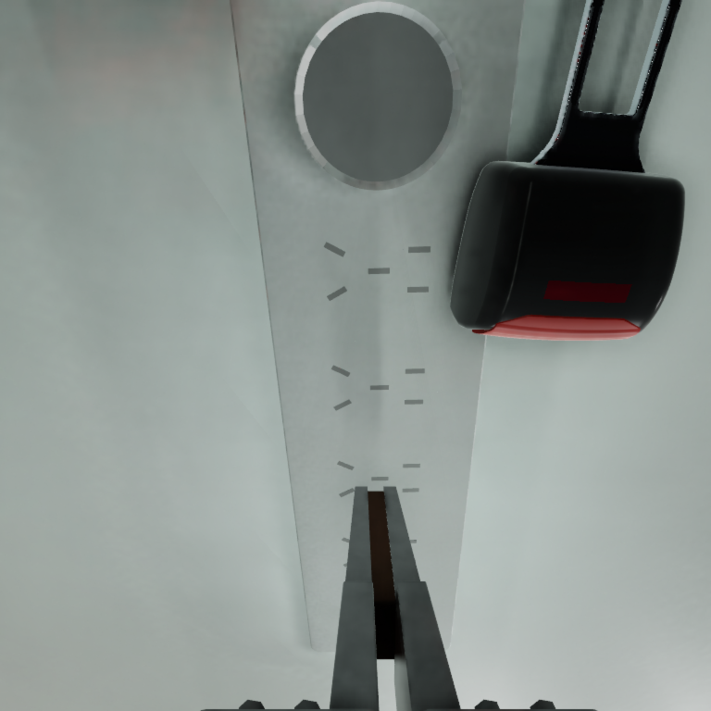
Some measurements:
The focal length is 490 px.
| the surface at [405, 362] distance to camera | 16.4 cm |
| lens-to-surface at [183, 679] distance | 26.7 cm |
| range to the surface at [189, 674] | 26.4 cm |
| the surface at [389, 401] depth value | 17.2 cm |
